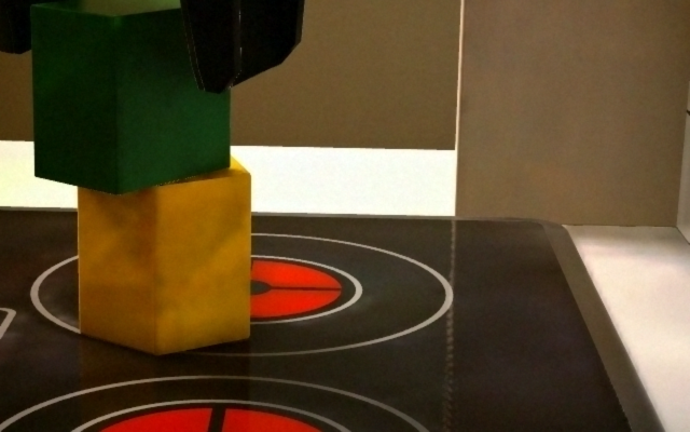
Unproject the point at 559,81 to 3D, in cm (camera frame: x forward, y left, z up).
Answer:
(51.3, -6.4, 4.0)

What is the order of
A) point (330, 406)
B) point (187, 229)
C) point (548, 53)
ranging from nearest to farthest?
point (330, 406) < point (187, 229) < point (548, 53)

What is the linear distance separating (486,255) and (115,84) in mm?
150

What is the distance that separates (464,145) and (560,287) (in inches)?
3.37

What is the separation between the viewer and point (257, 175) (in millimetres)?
581

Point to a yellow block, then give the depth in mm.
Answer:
(139, 248), 381 mm

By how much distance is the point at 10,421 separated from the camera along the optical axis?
0.345m

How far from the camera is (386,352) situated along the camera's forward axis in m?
0.392

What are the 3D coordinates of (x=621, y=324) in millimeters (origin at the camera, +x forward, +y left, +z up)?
(429, -69, -27)

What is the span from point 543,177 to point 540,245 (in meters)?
0.041

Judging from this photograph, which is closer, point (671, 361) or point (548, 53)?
point (671, 361)

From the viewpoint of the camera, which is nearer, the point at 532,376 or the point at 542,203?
the point at 532,376

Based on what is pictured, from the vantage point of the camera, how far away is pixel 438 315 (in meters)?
0.419

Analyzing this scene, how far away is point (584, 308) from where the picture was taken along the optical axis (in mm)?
429

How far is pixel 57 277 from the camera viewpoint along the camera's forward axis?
0.444 m

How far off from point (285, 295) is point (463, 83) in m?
0.112

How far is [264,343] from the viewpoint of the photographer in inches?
15.58

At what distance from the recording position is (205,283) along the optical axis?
38.8 cm
